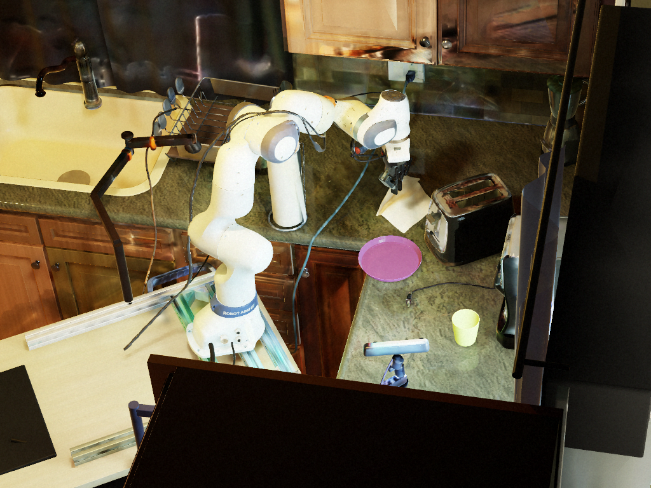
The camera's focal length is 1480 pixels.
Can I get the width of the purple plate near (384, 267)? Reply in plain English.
Close to 0.19 meters.
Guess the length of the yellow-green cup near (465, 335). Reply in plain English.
I make the yellow-green cup near (465, 335) about 0.10 meters.
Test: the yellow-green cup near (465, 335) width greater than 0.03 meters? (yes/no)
Yes.
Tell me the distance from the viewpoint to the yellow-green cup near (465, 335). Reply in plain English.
Approximately 4.03 meters.
